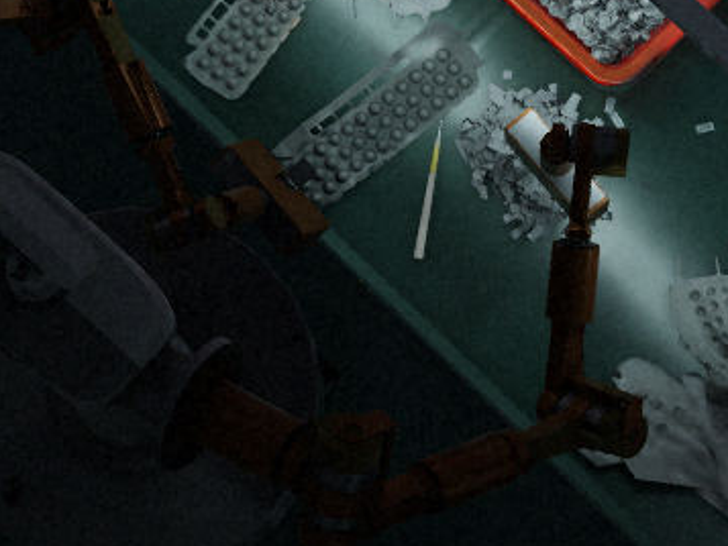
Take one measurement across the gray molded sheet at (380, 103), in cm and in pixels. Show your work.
True size ≈ 10.8 cm
Edges: (361, 78), (409, 140)
Size in pixels = √((409 - 361)² + (140 - 78)²) = 78 px
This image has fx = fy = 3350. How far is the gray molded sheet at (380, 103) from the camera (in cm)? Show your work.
Distance = focal length · true size / size in pixels = 3350 · 10.8 / 78 = 463.8 cm
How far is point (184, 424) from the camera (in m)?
3.839
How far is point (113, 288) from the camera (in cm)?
382.5
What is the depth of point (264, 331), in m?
4.838
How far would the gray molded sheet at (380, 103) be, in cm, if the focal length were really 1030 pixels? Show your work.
Distance = focal length · true size / size in pixels = 1030 · 10.8 / 78 = 142.6 cm
